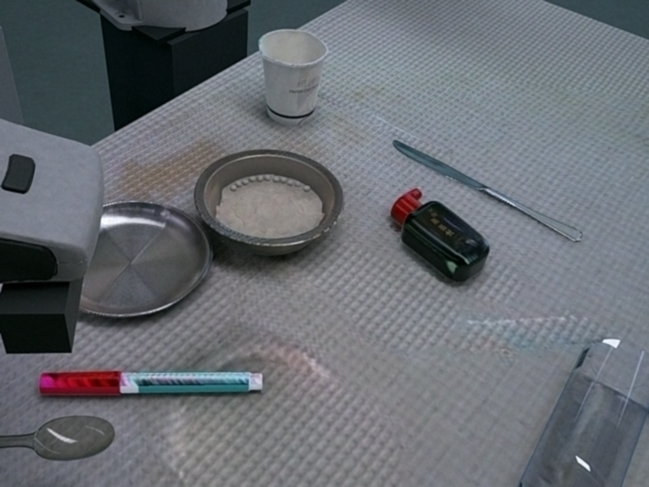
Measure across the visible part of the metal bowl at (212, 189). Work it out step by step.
Actual size ≈ 13.4 cm
Edge pixels: (194, 202), (344, 202)
Size in the image = 344 - 194 = 150 px
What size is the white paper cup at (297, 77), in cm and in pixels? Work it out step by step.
Actual size ≈ 10.2 cm
Edge pixels: (291, 29), (304, 123)
Size in the image = √((304 - 291)² + (123 - 29)²) = 95 px
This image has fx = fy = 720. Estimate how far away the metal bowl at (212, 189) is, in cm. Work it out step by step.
Distance from the camera = focal length · actual size / size in the image = 720 · 13.4 / 150 = 64.3 cm
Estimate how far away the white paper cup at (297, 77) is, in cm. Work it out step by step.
Distance from the camera = focal length · actual size / size in the image = 720 · 10.2 / 95 = 77.3 cm
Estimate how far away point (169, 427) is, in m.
0.513
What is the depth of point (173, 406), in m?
0.526
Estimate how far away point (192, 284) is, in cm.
60.2
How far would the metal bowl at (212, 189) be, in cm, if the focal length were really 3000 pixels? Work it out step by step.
Distance from the camera = focal length · actual size / size in the image = 3000 · 13.4 / 150 = 268.0 cm
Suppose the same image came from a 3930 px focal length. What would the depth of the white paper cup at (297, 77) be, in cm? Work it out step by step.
Distance from the camera = focal length · actual size / size in the image = 3930 · 10.2 / 95 = 422.0 cm
